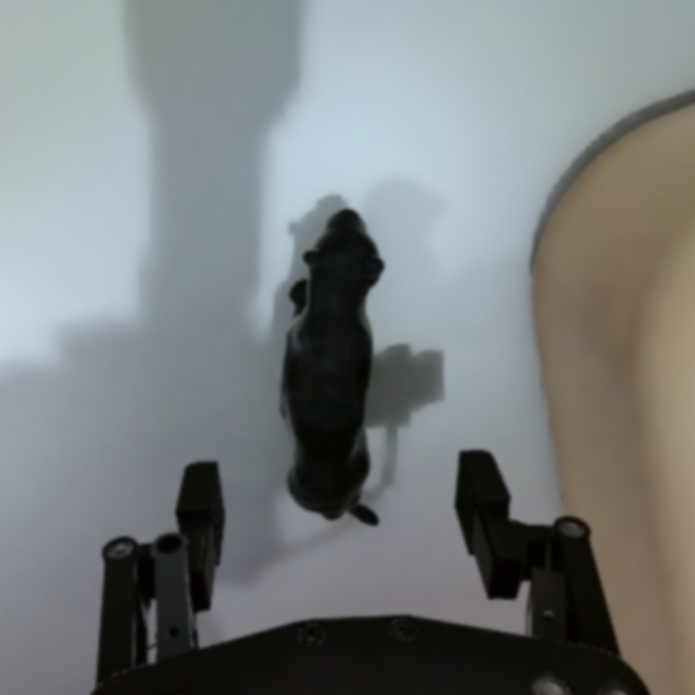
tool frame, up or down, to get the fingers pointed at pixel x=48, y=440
The gripper should go down.
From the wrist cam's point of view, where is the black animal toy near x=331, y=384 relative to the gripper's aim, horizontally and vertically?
1 millimetre to the left / 15 millimetres up.
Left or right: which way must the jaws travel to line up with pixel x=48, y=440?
Left.
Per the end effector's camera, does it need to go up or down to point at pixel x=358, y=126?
Up.
